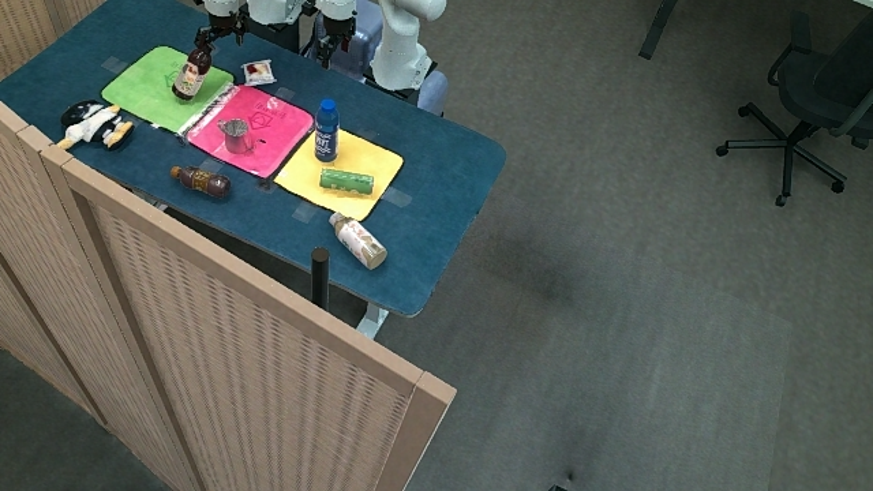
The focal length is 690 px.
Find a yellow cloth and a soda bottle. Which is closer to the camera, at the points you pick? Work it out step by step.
Yellow cloth: pixel (385, 162), depth ≈ 204.4 cm
Soda bottle: pixel (221, 186), depth ≈ 183.4 cm
Depths: 183.4 < 204.4
Closer to the camera: soda bottle
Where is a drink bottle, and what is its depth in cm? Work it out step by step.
Pixel: (377, 254)
Opposite edges: (337, 219), (380, 263)
Apparent size = √((380 - 337)² + (263 - 219)²) = 62 px
Actual size ≈ 16.6 cm
Distance = focal length · actual size / apparent size = 690 · 16.6 / 62 = 184.7 cm
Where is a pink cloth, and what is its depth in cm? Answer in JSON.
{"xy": [274, 123], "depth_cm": 206.3}
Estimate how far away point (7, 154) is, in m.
0.816
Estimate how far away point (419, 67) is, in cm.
226.2
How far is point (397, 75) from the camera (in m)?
2.184
